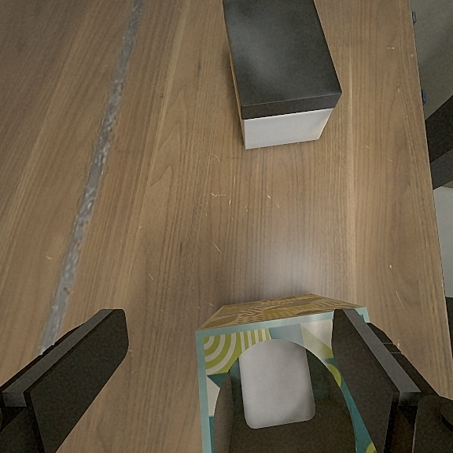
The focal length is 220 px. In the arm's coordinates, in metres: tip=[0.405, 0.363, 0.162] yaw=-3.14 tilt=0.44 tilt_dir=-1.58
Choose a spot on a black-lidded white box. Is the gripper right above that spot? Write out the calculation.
Black-lidded white box: at (263, 42)
Going straight down, the gripper lands at: (244, 293)
Error right in the image ~ 0.022 m
Error up in the image ~ 0.287 m
Image right, in the arm's axes = (cos(yaw), sin(yaw)) = (cos(-3.14), sin(-3.14)) = (-1.000, -0.002)
Image up, in the arm's axes = (-sin(yaw), cos(yaw)) = (0.002, -1.000)
Move = error right * image right + error up * image up = 0.022 * (-1.000, -0.002) + 0.287 * (0.002, -1.000) = (-0.021, -0.287) m
New position = tip + move = (0.405, 0.363) + (-0.021, -0.287) = (0.384, 0.076) m
Length of the move = sqrt((-0.021)**2 + (-0.287)**2) = 0.288 m
Lined up (within 0.02 m)? 0.288 >= 0.02, so no
